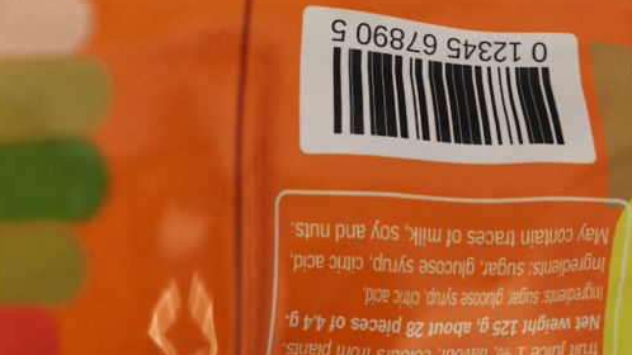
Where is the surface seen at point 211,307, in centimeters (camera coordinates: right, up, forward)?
(-1.1, -1.3, 7.2)

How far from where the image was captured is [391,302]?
7.9cm

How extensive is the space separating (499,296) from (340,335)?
0.060 feet

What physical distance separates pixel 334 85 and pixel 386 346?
0.030 metres

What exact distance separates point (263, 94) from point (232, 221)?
0.015 metres

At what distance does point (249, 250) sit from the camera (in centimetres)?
7.2

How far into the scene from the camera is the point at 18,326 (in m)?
0.072

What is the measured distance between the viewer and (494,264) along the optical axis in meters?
0.081

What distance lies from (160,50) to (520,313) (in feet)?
0.165

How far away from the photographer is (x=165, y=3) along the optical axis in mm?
75

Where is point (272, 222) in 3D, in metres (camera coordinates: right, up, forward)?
(-0.005, -0.005, 0.074)

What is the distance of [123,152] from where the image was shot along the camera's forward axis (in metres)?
0.071

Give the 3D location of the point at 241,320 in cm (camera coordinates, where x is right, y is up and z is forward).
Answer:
(-0.8, -1.5, 7.2)

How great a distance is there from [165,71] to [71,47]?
0.011m

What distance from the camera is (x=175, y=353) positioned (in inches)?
2.91

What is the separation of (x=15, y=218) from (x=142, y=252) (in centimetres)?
1.4

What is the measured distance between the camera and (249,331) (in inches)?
2.93

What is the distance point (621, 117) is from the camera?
0.286 ft
